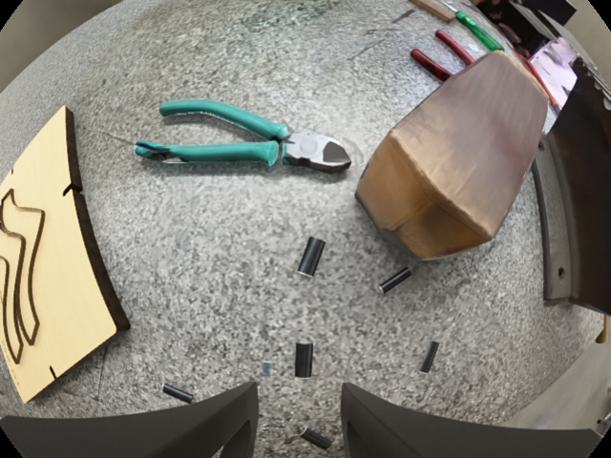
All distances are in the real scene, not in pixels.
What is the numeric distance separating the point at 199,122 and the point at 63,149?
0.151m

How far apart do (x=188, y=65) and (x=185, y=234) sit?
0.174m

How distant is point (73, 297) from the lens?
0.421 feet

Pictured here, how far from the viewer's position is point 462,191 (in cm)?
8.8

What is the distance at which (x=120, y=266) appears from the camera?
15.3cm

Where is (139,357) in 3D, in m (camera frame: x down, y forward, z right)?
(0.095, 0.140, -0.122)

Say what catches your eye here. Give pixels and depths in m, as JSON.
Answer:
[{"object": "light wooden board", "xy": [43, 213], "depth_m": 0.138}, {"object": "small black cylinder", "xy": [166, 390], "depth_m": 0.133}, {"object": "teal handled pliers", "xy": [335, 157], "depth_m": 0.158}, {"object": "brown wooden block", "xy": [463, 133], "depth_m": 0.095}]

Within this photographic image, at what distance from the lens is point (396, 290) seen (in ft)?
0.509

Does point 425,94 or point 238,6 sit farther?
point 238,6

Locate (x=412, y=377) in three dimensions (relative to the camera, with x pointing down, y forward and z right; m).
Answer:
(0.104, 0.143, 0.075)

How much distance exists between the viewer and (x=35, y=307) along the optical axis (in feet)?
0.403

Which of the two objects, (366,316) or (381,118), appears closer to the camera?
(366,316)

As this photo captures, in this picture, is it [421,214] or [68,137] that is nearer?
[421,214]

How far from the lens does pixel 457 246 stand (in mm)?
104

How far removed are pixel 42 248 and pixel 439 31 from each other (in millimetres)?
474

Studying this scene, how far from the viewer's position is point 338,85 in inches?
7.40

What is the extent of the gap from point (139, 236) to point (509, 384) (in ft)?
1.085

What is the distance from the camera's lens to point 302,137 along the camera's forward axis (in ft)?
0.526
